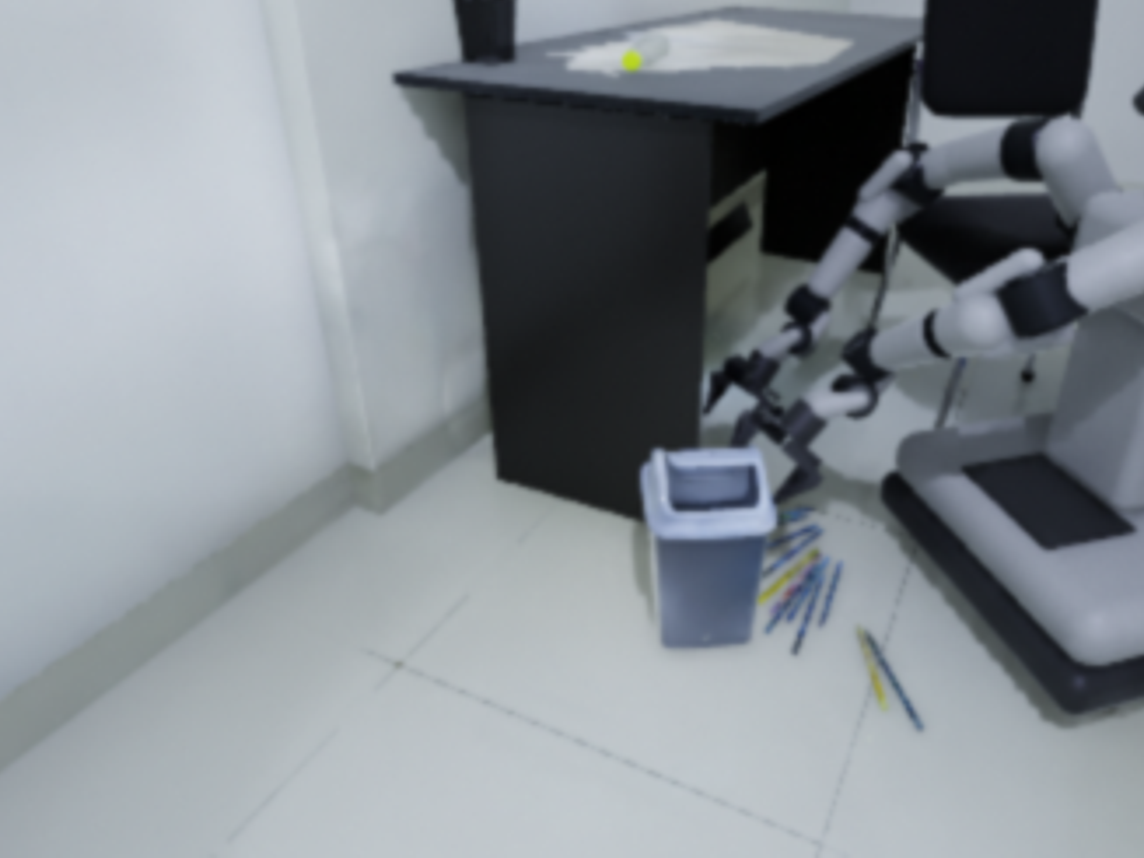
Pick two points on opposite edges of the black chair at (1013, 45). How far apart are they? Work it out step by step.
Actual size ≈ 32.9 cm
Edges: (924, 36), (1091, 53)
Size in pixels = √((1091 − 924)² + (53 − 36)²) = 168 px
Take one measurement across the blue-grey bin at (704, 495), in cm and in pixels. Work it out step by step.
Actual size ≈ 15.3 cm
Edges: (651, 549), (765, 545)
Size in pixels = √((765 − 651)² + (549 − 545)²) = 114 px
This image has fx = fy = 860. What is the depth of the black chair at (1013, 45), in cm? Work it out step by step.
Depth = focal length × actual size ÷ size in pixels = 860 × 32.9 ÷ 168 = 168.4 cm
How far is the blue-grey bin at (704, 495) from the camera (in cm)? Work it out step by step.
Depth = focal length × actual size ÷ size in pixels = 860 × 15.3 ÷ 114 = 115.4 cm
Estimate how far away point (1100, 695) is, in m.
1.06
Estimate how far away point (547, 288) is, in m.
1.36
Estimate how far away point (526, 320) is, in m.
1.41
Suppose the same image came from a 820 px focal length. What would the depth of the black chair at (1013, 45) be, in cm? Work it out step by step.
Depth = focal length × actual size ÷ size in pixels = 820 × 32.9 ÷ 168 = 160.6 cm
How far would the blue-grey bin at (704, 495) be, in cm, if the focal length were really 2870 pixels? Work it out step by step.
Depth = focal length × actual size ÷ size in pixels = 2870 × 15.3 ÷ 114 = 385.2 cm
